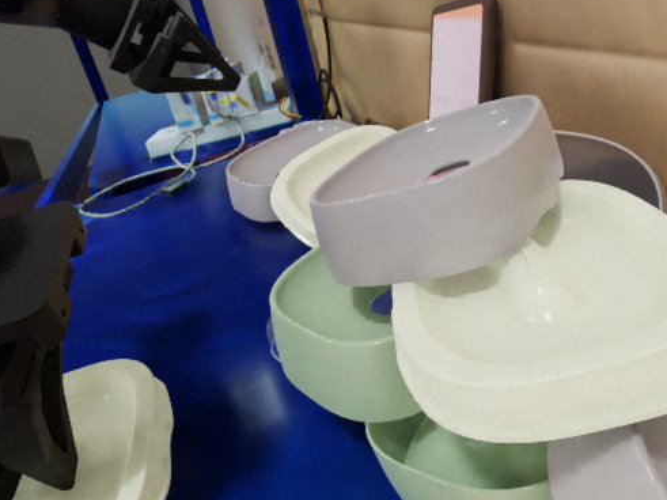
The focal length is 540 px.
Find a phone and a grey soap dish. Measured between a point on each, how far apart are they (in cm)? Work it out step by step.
Phone: at (467, 31), depth: about 34.4 cm
Grey soap dish: at (473, 228), depth: about 18.3 cm
Gap across the image: about 12.1 cm
Depth gap = 34.4 - 18.3 = 16.1 cm
Distance = sqrt(gap across the image^2 + depth gap^2) = sqrt(12.1^2 + 16.1^2) = 20.1 cm
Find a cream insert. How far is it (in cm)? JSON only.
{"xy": [598, 280], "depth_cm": 17.5}
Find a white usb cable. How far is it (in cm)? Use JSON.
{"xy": [170, 190], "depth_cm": 63.1}
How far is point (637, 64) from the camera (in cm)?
24.7
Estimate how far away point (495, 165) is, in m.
0.186
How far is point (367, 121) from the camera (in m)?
0.622
